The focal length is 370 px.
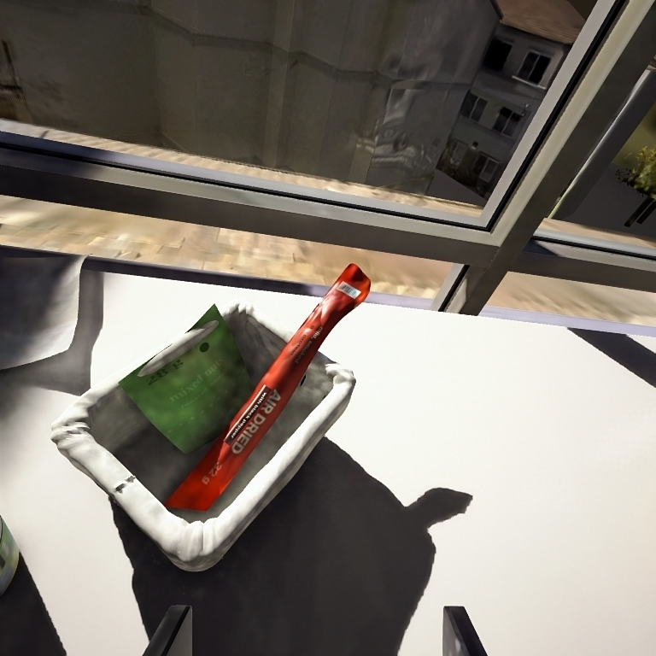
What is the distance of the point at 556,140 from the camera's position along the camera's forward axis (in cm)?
53.7

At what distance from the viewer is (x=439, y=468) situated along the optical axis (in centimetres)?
37.8

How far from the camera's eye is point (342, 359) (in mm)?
453

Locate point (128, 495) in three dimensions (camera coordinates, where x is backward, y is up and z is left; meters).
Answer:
(-0.221, -0.100, 0.118)

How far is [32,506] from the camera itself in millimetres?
280

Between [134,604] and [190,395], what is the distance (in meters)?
0.14

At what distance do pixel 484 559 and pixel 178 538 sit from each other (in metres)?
0.26

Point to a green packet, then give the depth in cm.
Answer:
(177, 398), 30.1 cm

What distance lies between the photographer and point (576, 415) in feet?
1.55

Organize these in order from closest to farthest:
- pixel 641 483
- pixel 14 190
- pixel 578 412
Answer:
pixel 641 483
pixel 578 412
pixel 14 190

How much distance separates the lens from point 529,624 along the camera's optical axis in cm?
29.7

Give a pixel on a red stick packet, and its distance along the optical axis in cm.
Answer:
(271,405), 31.2 cm

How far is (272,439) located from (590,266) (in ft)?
2.20

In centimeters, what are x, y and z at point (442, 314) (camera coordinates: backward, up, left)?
(-56.0, 2.0, -17.2)

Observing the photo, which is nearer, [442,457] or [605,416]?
[442,457]

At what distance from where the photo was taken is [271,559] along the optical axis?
290 mm

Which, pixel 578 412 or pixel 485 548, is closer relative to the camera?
pixel 485 548

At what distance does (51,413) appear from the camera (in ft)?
1.09

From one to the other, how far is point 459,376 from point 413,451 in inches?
5.42
